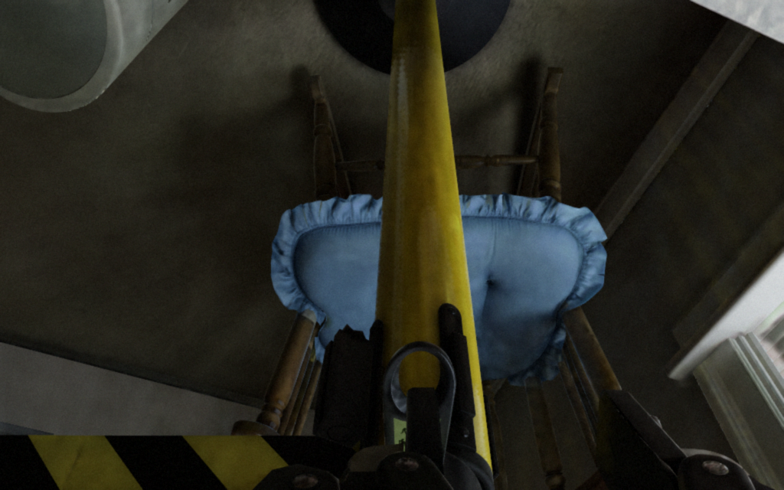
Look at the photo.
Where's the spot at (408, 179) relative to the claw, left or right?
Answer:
Left.
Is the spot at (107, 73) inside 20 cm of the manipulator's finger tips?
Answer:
No.
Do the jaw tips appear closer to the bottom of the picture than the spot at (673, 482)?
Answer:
No.
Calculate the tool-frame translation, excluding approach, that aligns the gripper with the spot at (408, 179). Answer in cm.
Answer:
2.2 cm left, 4.0 cm up.
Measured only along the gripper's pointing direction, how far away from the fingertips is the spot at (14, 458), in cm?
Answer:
Roughly 20.3 cm.
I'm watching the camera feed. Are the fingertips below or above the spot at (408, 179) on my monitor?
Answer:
Below.
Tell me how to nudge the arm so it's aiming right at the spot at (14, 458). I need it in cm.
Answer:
26.3 cm left, 12.1 cm down.
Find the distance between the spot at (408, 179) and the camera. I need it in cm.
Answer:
Roughly 49.5 cm.
